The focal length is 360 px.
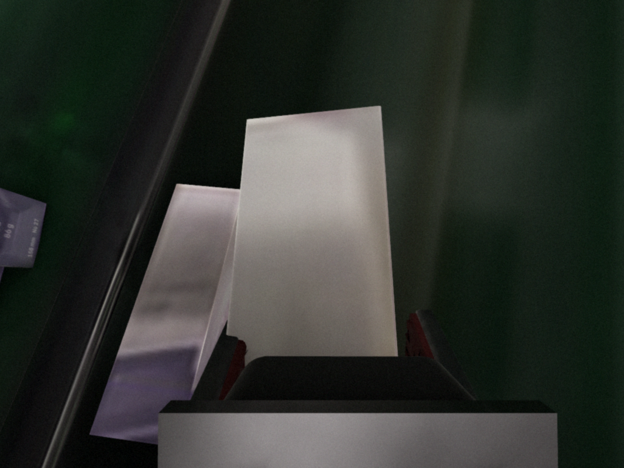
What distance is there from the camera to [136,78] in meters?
0.316

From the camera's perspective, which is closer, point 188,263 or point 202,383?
point 202,383

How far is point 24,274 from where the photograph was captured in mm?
272

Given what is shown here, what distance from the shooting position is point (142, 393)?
0.204m

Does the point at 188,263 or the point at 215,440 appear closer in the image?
the point at 215,440

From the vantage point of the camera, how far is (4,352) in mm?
257

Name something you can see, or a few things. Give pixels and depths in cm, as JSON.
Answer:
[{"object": "product box", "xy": [308, 221], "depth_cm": 11.5}]

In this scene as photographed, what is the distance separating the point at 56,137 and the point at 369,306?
12.47 inches

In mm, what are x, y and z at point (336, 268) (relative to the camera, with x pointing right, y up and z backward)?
(7, -10, -108)

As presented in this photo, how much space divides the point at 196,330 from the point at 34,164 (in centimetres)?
20.6

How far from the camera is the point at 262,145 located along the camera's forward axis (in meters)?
0.129

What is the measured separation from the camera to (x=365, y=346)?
9.8 cm

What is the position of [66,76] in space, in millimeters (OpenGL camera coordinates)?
(-210, 135, -319)

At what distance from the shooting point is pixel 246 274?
0.112 metres

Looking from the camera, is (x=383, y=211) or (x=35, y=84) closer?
(x=383, y=211)

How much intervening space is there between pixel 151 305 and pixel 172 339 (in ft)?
0.084

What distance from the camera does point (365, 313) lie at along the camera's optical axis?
0.101 meters

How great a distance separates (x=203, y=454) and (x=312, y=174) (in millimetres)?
103
